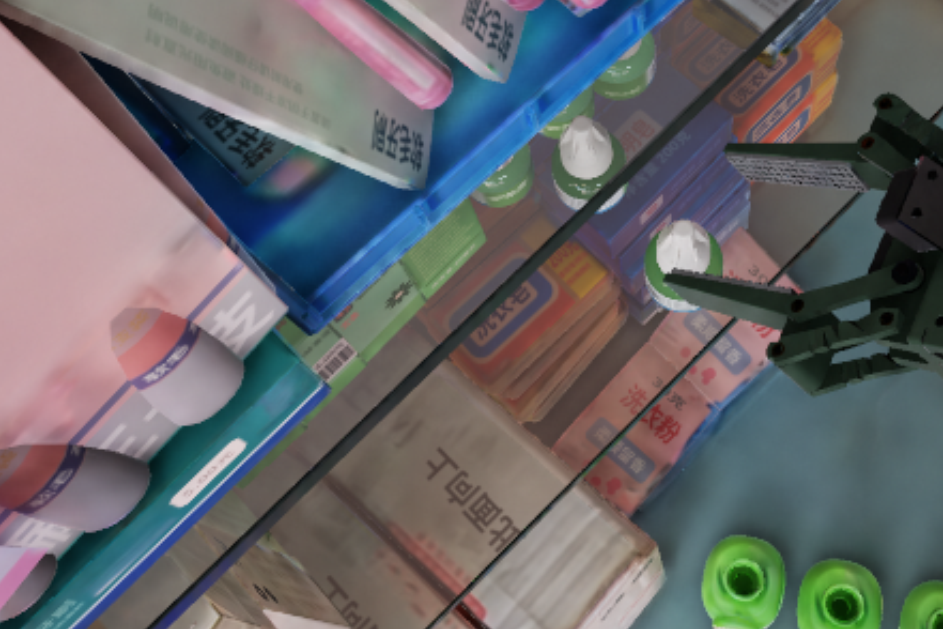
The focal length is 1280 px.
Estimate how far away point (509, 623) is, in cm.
72.2
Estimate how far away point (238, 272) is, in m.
0.314
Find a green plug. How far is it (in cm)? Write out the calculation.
Pixel: (743, 608)
Opposite edges: (705, 606), (780, 606)
Size in the image = 780 - 705 = 75 px
Physical size: about 4.9 cm
Distance = focal length * physical size / size in the image = 1280 * 4.9 / 75 = 83.6 cm
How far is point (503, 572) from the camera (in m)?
0.734
